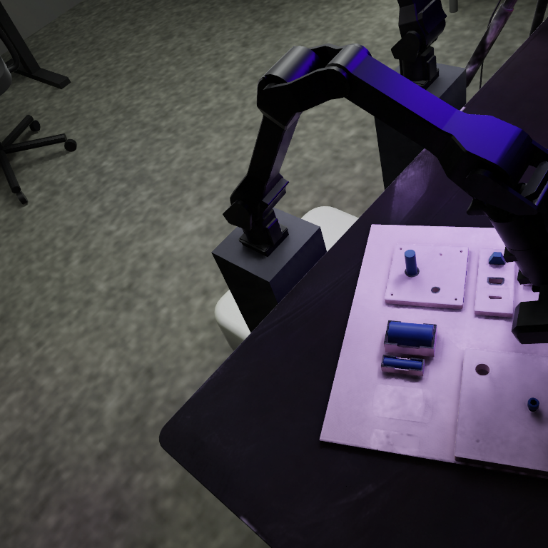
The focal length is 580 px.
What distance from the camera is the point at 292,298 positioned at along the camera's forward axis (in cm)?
92.2

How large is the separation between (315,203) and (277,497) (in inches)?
60.27

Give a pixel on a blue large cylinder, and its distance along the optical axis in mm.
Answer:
(405, 330), 787 mm

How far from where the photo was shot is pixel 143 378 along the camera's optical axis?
1.831m

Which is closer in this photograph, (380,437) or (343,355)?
(380,437)

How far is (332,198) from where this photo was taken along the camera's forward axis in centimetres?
214.5

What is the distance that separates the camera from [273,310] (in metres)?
0.915

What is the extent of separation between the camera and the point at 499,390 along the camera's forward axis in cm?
72.1

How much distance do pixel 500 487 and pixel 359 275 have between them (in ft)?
1.194

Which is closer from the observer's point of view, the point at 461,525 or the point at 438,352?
the point at 461,525

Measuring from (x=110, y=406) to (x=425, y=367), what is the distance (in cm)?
126.5

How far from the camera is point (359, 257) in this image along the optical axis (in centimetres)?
94.1

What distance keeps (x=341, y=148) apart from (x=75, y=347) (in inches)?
48.99

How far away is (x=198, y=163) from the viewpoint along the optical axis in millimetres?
2493

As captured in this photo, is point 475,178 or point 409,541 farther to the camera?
point 409,541

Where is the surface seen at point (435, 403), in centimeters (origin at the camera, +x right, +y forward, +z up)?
(20.6, 74.5, -16.5)

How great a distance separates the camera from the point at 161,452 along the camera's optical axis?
5.415 feet

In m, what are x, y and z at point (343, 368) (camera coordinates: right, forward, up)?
(0.096, 0.811, -0.131)
